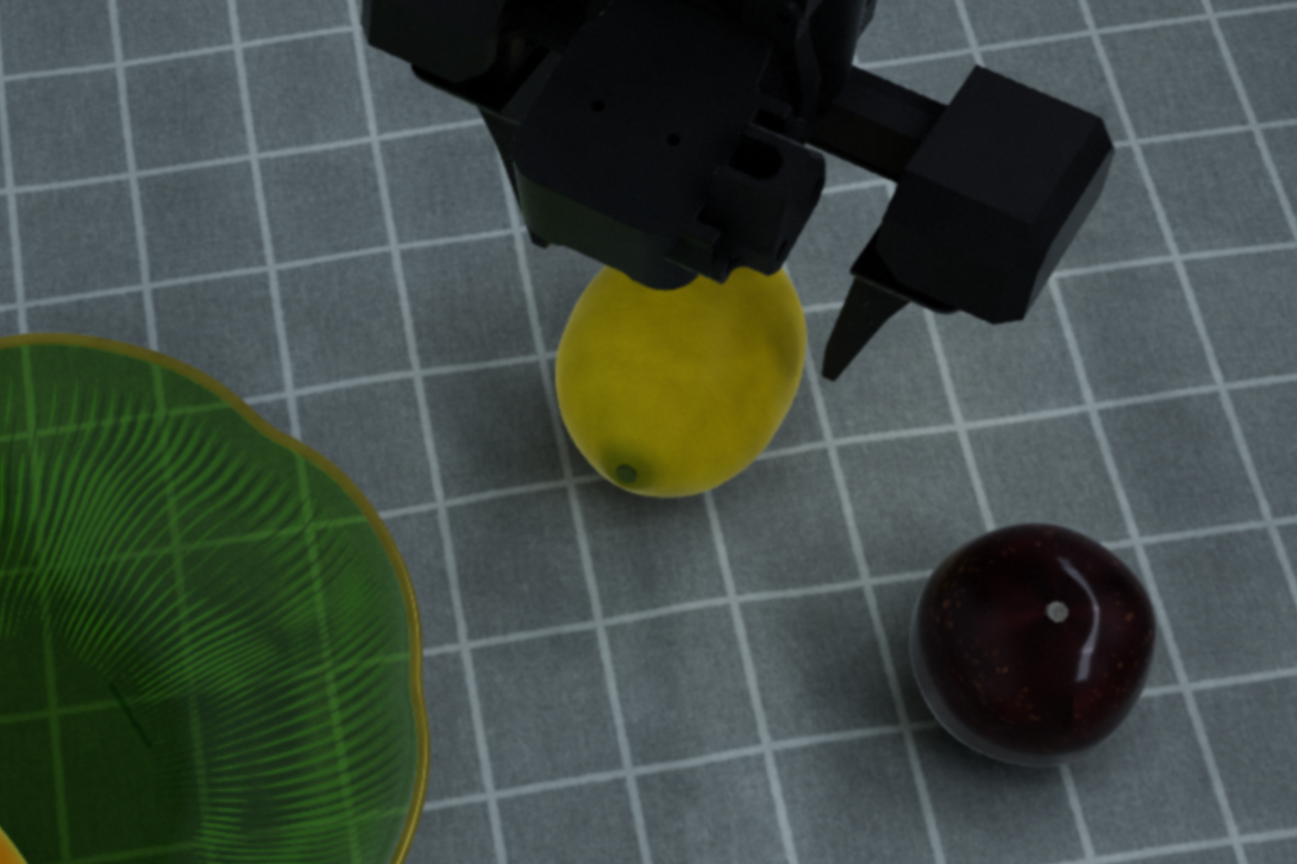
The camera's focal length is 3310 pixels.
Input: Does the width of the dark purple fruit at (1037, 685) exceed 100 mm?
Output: No.
